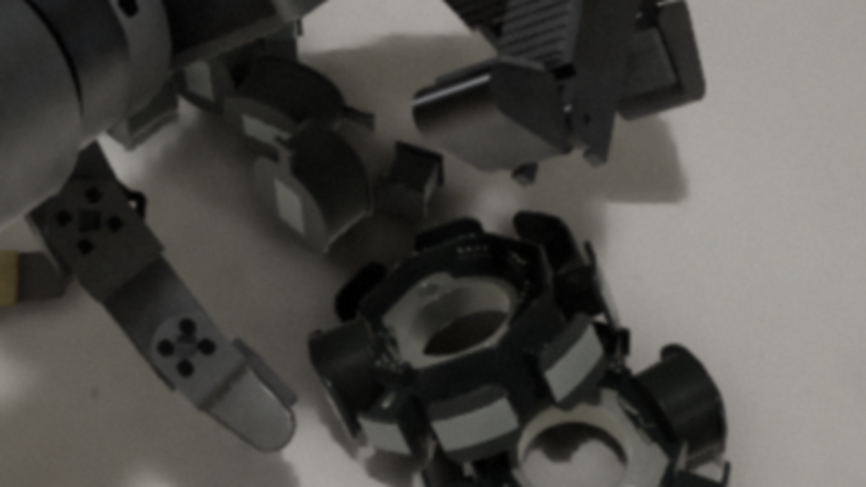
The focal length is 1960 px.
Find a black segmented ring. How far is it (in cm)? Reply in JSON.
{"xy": [525, 280], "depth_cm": 54.3}
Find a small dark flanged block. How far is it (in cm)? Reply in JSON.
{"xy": [414, 164], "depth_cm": 60.4}
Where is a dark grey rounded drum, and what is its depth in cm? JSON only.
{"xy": [318, 168], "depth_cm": 57.6}
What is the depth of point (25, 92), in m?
0.341
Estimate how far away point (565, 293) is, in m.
0.534
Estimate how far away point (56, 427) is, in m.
0.567
